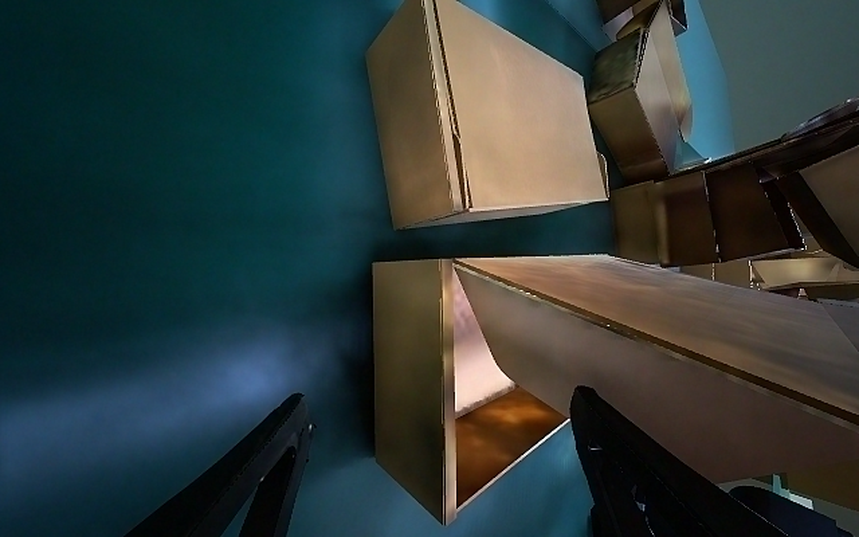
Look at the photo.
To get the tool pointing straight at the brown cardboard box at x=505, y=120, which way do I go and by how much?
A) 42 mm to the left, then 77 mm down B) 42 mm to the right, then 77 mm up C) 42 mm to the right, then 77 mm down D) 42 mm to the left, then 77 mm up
B
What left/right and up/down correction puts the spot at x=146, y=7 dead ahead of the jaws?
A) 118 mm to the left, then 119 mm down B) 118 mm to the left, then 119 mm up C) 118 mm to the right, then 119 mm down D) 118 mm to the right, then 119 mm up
B
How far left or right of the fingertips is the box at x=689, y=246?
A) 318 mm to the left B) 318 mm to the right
B
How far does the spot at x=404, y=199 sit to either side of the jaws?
18 mm to the left
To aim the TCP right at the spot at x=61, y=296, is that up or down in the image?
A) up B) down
A
